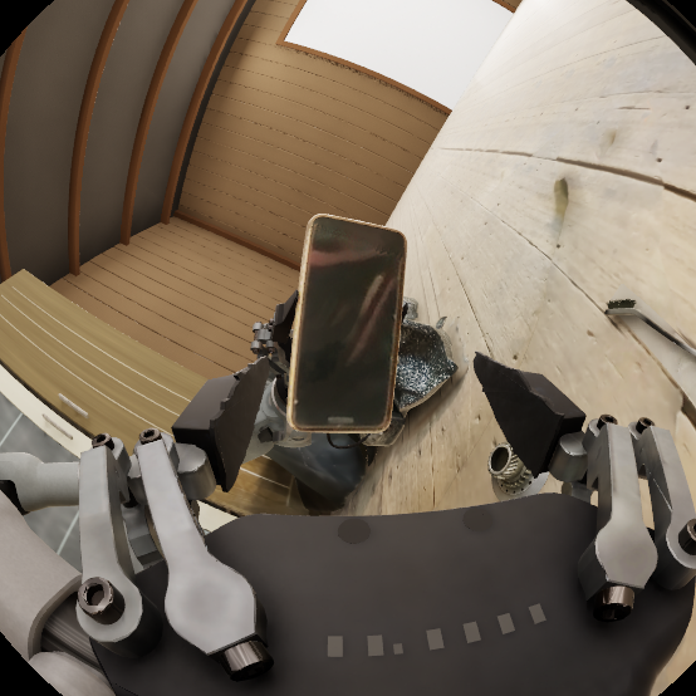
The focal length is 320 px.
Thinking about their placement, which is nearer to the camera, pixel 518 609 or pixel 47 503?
pixel 518 609

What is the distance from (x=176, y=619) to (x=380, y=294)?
0.22 metres

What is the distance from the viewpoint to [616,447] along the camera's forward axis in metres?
0.04

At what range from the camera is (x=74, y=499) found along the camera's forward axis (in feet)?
1.29

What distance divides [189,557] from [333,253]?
20.6cm

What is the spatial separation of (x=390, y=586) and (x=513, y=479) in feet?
1.28

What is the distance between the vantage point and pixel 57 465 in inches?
15.83

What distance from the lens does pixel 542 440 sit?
72mm

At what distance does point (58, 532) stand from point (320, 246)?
38.36 inches

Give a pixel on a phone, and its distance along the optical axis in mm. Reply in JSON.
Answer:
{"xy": [349, 376], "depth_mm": 221}

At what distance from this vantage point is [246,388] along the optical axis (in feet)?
0.31

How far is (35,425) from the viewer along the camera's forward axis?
0.63m

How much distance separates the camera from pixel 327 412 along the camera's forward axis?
217 millimetres

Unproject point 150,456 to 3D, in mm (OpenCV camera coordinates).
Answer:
(-35, 19, 47)

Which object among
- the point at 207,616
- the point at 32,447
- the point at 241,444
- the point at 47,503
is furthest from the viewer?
the point at 32,447

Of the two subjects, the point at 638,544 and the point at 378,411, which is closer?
the point at 638,544

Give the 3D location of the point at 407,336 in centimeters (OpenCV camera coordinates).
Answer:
(13.9, -2.8, 73.0)

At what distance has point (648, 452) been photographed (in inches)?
1.71
